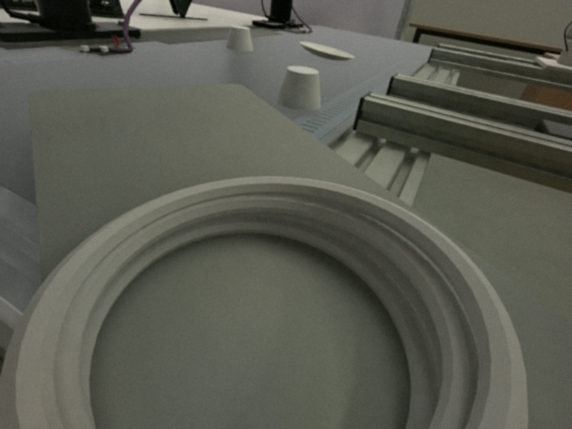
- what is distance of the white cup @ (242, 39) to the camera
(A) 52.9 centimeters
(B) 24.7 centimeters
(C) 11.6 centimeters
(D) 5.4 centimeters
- A
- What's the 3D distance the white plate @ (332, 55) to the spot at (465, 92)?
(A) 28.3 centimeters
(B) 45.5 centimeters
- A
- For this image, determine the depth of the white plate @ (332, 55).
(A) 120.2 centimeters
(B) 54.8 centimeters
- B
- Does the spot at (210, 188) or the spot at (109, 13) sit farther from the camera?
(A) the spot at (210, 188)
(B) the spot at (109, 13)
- B
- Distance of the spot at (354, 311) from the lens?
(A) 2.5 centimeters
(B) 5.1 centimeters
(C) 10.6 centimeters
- C
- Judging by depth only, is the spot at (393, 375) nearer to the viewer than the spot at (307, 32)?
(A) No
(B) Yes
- B
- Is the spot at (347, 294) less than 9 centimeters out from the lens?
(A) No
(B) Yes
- A
